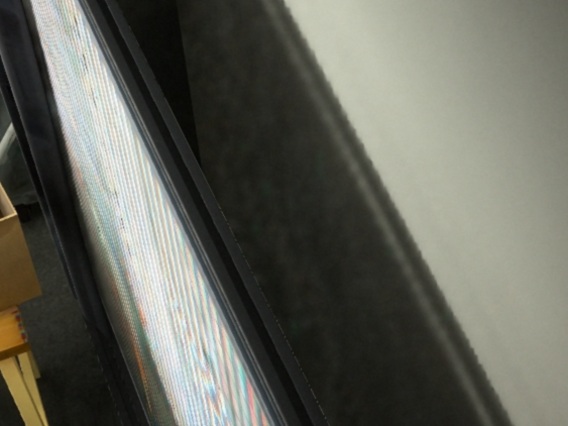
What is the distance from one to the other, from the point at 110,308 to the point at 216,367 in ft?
6.61

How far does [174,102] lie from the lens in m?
3.44

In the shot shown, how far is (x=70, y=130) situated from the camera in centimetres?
268.6

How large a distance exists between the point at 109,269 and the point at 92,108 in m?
1.01

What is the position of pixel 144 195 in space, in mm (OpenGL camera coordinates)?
(-196, 25, -1679)

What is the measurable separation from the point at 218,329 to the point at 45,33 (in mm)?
1220

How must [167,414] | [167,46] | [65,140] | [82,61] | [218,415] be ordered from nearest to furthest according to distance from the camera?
[218,415] → [82,61] → [167,414] → [65,140] → [167,46]

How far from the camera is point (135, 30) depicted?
319.7 centimetres

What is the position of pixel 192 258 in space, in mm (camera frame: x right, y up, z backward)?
(-109, -55, -1419)

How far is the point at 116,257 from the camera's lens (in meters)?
2.60

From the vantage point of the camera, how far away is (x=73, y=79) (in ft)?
7.13

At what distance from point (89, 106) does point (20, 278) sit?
92.7 centimetres

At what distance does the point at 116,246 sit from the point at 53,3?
0.63m

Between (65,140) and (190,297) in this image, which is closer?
(190,297)

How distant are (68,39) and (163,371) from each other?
724 mm

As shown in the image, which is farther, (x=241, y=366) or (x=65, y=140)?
(x=65, y=140)

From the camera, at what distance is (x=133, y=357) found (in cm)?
321.1

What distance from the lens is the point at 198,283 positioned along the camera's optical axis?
1.44 metres

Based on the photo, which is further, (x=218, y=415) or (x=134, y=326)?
(x=134, y=326)

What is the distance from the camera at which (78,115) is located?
2.33 metres

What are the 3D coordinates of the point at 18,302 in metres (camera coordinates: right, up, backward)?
(-0.650, -0.219, -2.915)

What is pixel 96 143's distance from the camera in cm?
215.2

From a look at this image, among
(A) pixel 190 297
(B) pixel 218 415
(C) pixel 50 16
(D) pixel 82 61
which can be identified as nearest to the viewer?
(A) pixel 190 297
